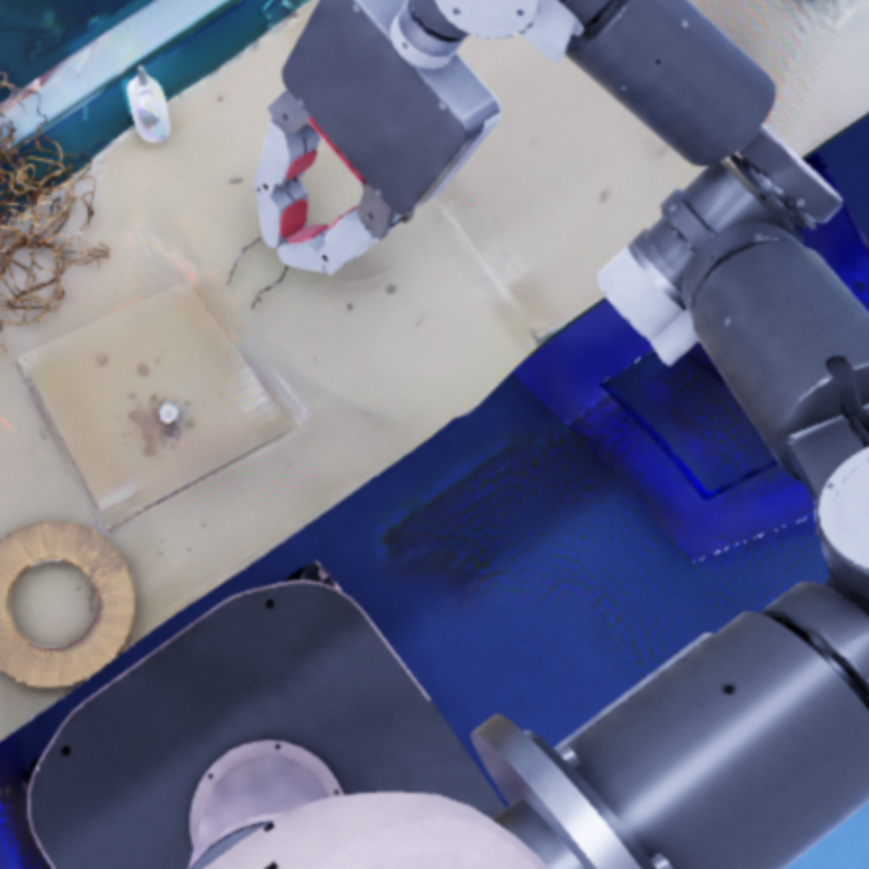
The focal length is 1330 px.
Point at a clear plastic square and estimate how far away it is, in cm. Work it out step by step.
Location: (137, 370)
Opposite edges: (62, 445), (239, 352)
Size in the image = √((239 − 62)² + (445 − 352)²) = 200 px
True size ≈ 17.0 cm
Depth = focal length × true size / size in the image = 1330 × 17.0 / 200 = 113.0 cm
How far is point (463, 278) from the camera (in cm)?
115.0
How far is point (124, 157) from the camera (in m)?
1.165
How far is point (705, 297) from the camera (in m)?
0.759
